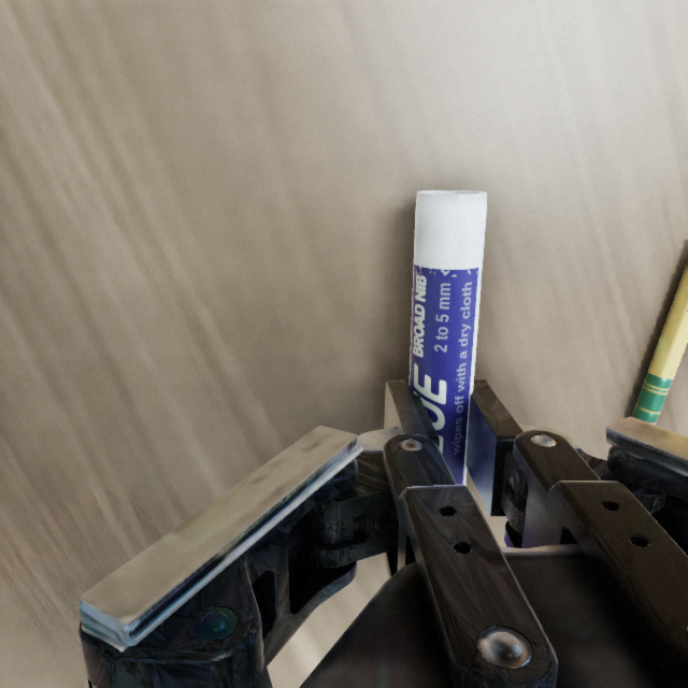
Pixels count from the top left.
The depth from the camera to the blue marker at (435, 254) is fourteen centimetres.
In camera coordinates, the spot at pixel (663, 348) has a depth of seventeen centimetres.
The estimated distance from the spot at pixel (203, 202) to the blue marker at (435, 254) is six centimetres.
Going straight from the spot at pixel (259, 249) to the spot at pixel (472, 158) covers six centimetres.
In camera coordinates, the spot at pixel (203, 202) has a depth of sixteen centimetres.
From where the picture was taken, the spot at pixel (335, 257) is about sixteen centimetres away.
